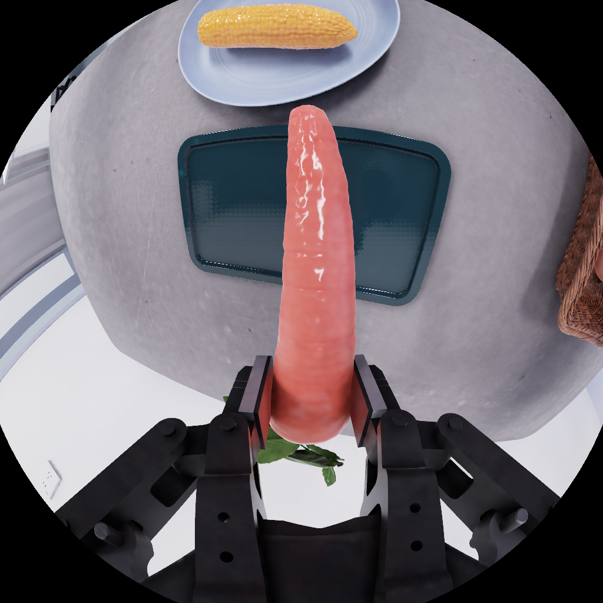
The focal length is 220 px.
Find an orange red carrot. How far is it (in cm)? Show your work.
Location: (298, 394)
Endpoints: (281, 292), (355, 299)
Apparent size = √((355 − 281)² + (299 − 292)²) = 74 px
Physical size ≈ 2.5 cm
Distance from the camera = focal length × physical size / apparent size = 220 × 2.5 / 74 = 7.4 cm
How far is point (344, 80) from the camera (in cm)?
10.1
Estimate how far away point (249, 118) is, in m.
0.155
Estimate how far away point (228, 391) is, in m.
0.452
